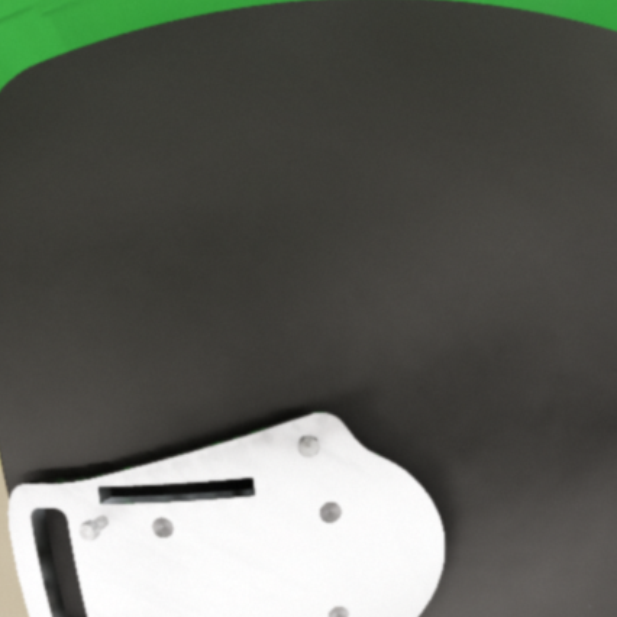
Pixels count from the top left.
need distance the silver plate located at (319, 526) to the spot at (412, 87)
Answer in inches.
13.2
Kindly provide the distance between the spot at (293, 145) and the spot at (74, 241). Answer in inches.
6.7
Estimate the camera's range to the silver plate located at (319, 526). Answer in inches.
8.9
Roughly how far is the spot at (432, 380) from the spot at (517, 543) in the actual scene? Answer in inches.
5.6
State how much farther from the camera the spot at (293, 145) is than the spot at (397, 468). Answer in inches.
2.4
